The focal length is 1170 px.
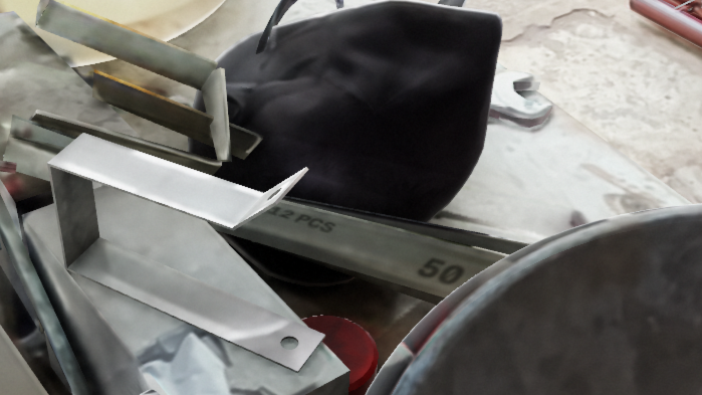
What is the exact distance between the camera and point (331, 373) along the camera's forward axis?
380 millimetres

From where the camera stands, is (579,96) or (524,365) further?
(579,96)

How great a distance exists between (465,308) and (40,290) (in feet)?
0.510

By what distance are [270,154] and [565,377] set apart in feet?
0.525

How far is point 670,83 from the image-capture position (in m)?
1.848

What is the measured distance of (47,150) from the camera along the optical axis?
1.466ft

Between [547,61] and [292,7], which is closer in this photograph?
[292,7]

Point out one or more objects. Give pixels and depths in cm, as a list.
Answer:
- bent silver strip [78, 228]: 40.7 cm

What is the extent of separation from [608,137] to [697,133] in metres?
0.140

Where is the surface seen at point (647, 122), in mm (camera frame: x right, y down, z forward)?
(449, -114, 1769)

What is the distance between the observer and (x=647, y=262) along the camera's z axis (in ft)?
1.474

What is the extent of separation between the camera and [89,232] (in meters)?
0.414

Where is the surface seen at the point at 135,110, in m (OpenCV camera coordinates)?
(-0.092, -0.037, 0.501)

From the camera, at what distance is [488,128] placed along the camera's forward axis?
62.3 centimetres

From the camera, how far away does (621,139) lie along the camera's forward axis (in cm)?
173.4

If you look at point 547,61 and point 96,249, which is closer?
point 96,249

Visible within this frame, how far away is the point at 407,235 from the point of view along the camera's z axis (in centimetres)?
49.0

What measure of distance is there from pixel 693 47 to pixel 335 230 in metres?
1.576
